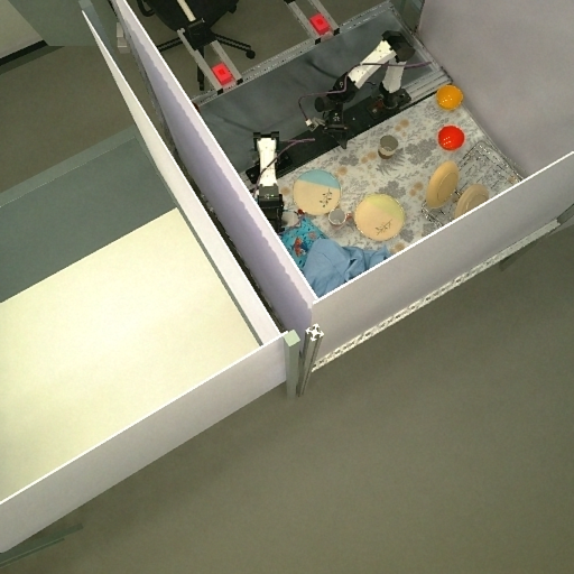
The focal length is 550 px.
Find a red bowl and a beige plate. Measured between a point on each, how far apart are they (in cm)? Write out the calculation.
Red bowl: pixel (454, 137), depth ≈ 235.7 cm
Beige plate: pixel (375, 224), depth ≈ 225.8 cm
Gap across the image ≈ 52.6 cm
Depth gap = 235.7 - 225.8 = 9.9 cm
Total distance = √(gap across the image² + depth gap²) = √(52.6² + 9.9²) = 53.5 cm
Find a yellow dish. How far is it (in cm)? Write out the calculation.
Pixel: (448, 183)
Edges: (431, 208), (453, 162)
Apparent size = √((453 - 431)² + (208 - 162)²) = 51 px
Real size ≈ 19.5 cm
Distance = focal length · real size / apparent size = 550 · 19.5 / 51 = 210.3 cm
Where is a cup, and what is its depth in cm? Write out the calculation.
Pixel: (387, 141)
Edges: (381, 157), (392, 135)
Apparent size = √((392 - 381)² + (157 - 135)²) = 25 px
Real size ≈ 10.0 cm
Distance = focal length · real size / apparent size = 550 · 10.0 / 25 = 220.0 cm
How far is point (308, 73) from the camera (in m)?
2.47
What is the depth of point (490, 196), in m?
2.30
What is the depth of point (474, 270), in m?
2.27
